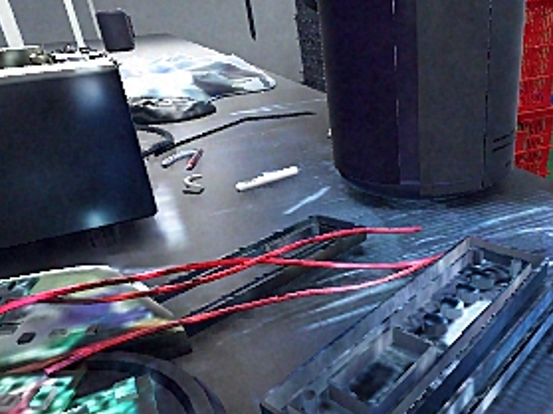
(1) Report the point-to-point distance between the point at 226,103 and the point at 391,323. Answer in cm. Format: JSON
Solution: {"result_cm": 54.2}
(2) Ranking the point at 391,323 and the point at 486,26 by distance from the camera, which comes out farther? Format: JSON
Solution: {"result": "point at 486,26"}
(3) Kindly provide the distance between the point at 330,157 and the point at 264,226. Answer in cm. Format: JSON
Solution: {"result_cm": 12.7}
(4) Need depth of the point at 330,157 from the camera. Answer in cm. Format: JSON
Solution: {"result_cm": 37.0}
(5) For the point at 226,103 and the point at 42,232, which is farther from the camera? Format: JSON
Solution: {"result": "point at 226,103"}
